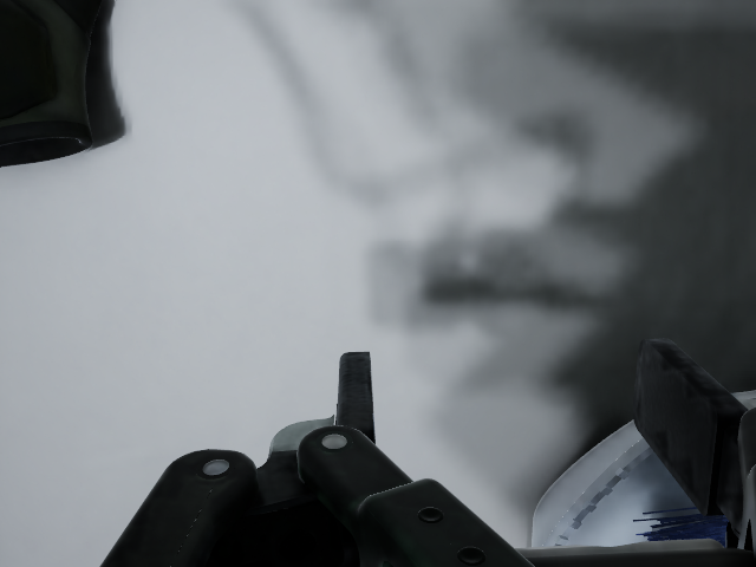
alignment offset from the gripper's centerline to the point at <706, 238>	8.8cm right, 1.1cm up.
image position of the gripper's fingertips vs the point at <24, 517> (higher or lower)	Higher.
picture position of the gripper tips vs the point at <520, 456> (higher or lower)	Higher.
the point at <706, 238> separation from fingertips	12.2cm.
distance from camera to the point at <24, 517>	29.1cm.
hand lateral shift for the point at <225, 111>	7.5cm left.
